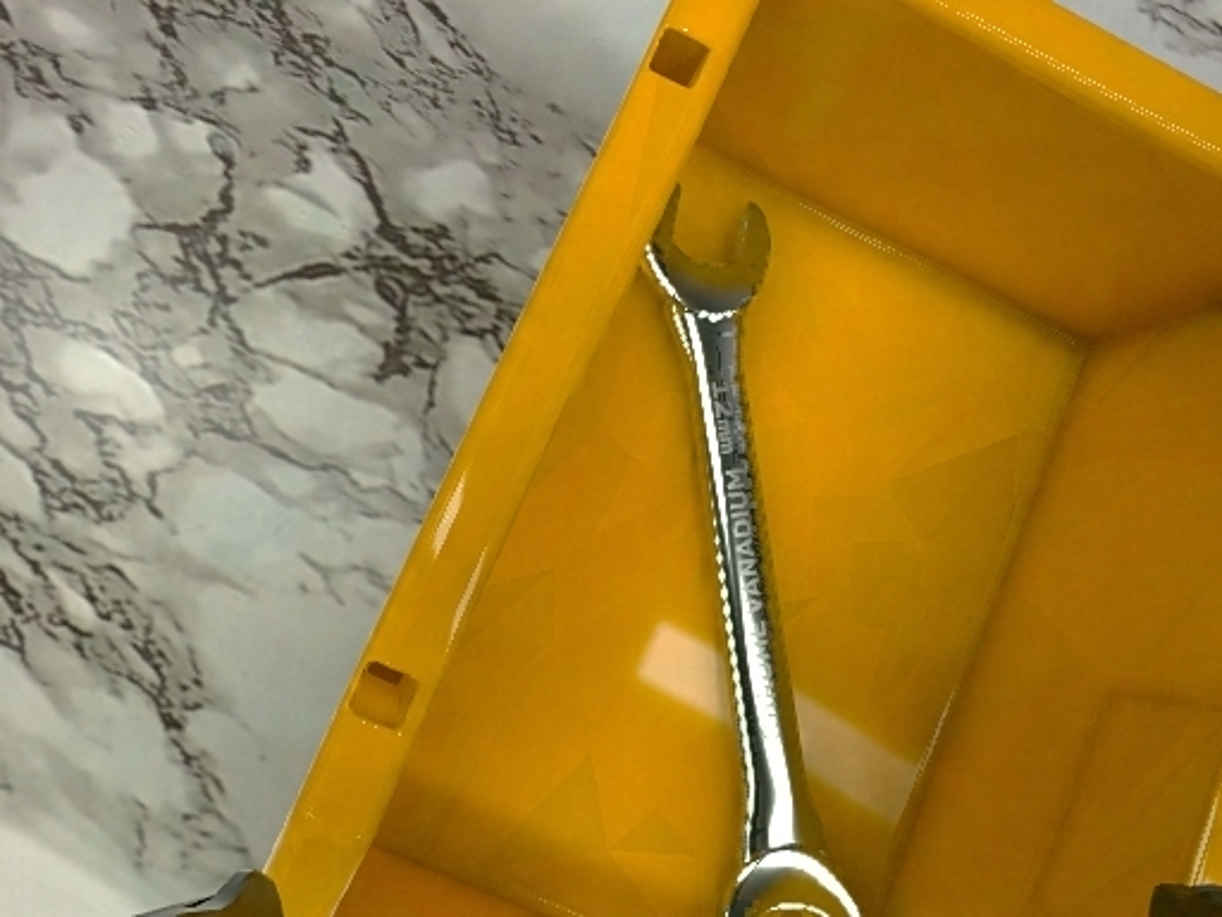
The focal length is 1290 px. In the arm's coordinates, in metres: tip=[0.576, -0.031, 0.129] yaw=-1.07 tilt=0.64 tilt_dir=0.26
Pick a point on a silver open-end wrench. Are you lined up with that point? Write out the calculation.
Silver open-end wrench: pixel (776, 786)
Where the gripper would land if it went straight down: (524, 691)
Offset right in the image ≈ 0.046 m
Offset up in the image ≈ -0.017 m
Image right, in the arm's axes = (cos(yaw), sin(yaw)) = (cos(-1.07), sin(-1.07)) = (0.480, -0.877)
Image up, in the arm's axes = (-sin(yaw), cos(yaw)) = (0.877, 0.480)
Move = offset right × image right + offset up × image up = 0.046 × (0.480, -0.877) + (-0.017) × (0.877, 0.480) = (0.007, -0.049) m
New position = tip + move = (0.576, -0.031) + (0.007, -0.049) = (0.583, -0.080) m
Distance to move = √(0.007² + (-0.049)²) = 0.049 m
Lined up (within 0.02 m)? 0.049 ≥ 0.02, so no
